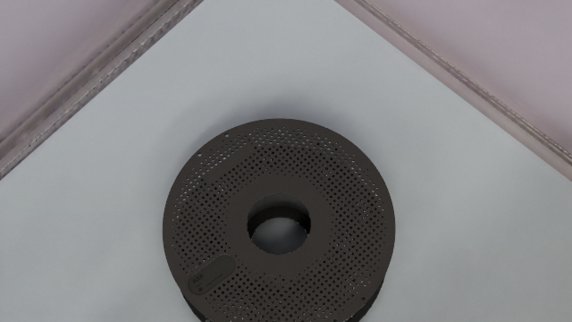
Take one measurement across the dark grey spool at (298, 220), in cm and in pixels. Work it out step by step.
Real size ≈ 20.0 cm
Opposite edges: (162, 220), (394, 220)
Apparent size = 394 - 162 = 232 px
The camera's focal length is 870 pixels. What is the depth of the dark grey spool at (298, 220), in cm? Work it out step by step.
Depth = focal length · real size / apparent size = 870 · 20.0 / 232 = 75.0 cm
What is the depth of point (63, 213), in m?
0.829
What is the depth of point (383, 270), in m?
0.735
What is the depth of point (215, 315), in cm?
72.2
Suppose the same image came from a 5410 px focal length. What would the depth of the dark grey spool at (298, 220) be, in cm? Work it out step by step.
Depth = focal length · real size / apparent size = 5410 · 20.0 / 232 = 466.4 cm
